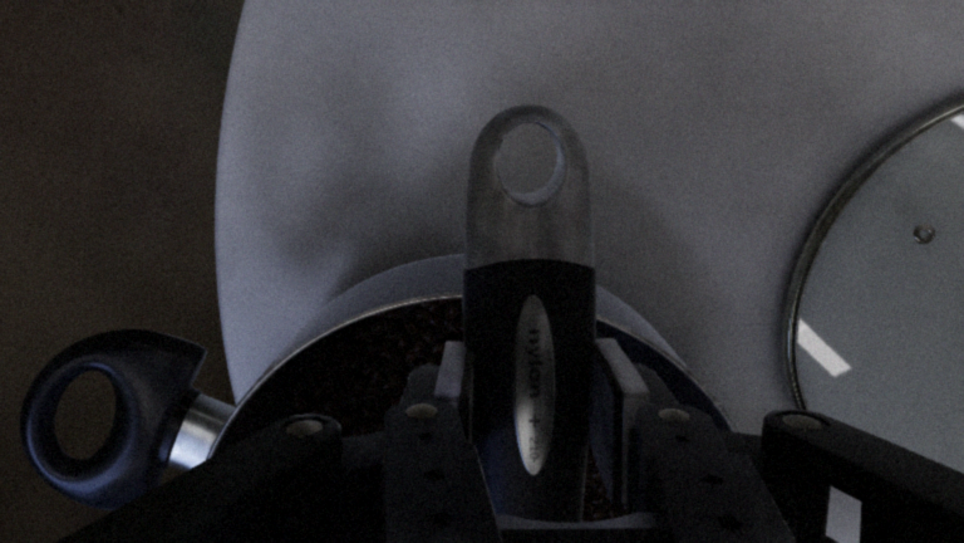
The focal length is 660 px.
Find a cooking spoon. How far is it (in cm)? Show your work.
Location: (522, 368)
Edge pixels: (463, 313), (595, 313)
Size in pixels = 595 - 463 = 132 px
Real size ~ 2.8 cm
Distance = focal length * real size / size in pixels = 660 * 2.8 / 132 = 14.0 cm
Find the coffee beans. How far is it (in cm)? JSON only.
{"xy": [429, 322], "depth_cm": 35.6}
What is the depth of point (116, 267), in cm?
110.0
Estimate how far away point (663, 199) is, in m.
0.348
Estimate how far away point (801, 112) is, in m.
0.338
